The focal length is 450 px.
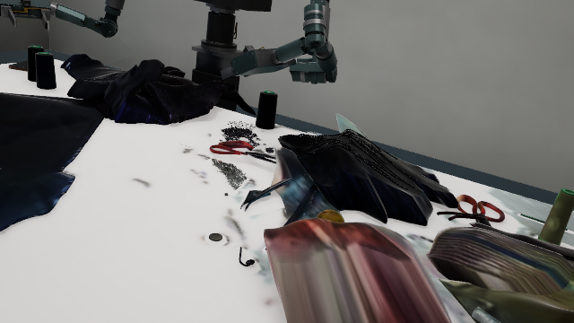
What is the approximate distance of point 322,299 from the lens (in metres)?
0.585

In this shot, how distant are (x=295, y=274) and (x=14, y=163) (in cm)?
63.8

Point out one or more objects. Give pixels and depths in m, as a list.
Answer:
- black thread cone (266, 117): 1.337 m
- small yellow disc (328, 213): 0.748 m
- black garment (155, 91): 1.289 m

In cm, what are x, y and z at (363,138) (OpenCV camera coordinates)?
(19.7, -5.9, 115.8)

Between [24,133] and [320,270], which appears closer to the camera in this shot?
[320,270]

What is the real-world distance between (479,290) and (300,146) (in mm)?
548

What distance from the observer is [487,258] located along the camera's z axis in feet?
2.432

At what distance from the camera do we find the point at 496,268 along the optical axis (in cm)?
71.6

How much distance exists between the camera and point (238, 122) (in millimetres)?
1386

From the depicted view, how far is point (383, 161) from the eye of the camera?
107.9cm

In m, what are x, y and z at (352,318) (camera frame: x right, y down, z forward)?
(0.083, 0.200, 0.574)

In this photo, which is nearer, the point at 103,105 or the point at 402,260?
the point at 402,260

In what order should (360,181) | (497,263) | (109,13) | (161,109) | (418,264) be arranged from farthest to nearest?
(109,13) > (161,109) > (360,181) > (497,263) > (418,264)

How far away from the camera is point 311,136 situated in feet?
3.727

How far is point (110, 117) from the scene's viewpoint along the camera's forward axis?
122.8cm

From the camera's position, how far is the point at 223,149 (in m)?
1.138

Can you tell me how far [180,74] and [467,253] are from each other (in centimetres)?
114.1

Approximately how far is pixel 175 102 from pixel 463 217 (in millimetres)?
838
